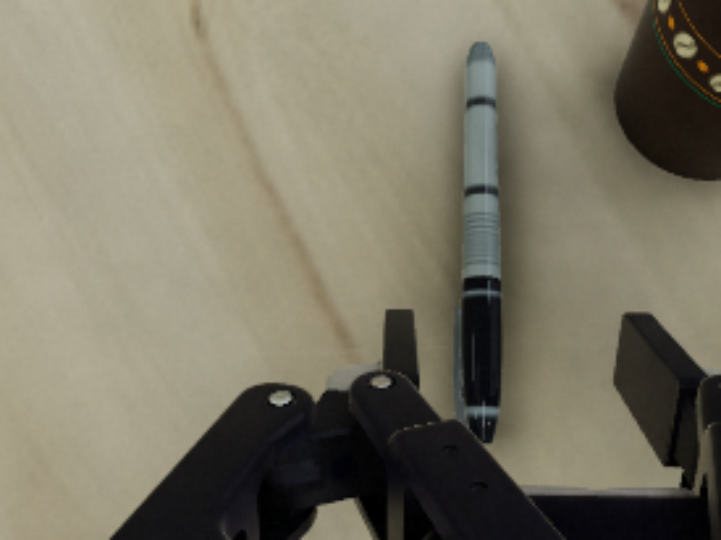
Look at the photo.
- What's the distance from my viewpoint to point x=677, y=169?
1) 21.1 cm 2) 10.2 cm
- 1
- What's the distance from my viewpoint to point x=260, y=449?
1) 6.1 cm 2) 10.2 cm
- 2
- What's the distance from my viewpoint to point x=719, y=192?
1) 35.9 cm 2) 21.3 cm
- 2
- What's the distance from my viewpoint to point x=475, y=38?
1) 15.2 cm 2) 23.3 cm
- 2
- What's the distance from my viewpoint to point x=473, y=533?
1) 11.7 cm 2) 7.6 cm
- 2
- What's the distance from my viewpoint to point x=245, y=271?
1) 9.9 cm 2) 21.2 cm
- 2
